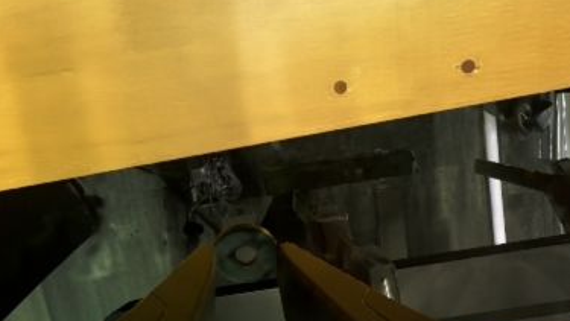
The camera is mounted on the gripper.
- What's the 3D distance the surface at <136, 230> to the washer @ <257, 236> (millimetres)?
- Best guess: 1080 mm.
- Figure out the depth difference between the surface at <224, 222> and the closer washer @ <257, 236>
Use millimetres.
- by 1006 mm
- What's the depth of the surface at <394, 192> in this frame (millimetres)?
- About 1085 mm.
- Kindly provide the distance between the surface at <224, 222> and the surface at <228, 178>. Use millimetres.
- approx 174 mm
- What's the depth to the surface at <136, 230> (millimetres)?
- Approximately 1062 mm.
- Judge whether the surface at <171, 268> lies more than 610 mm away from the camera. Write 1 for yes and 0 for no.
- 1
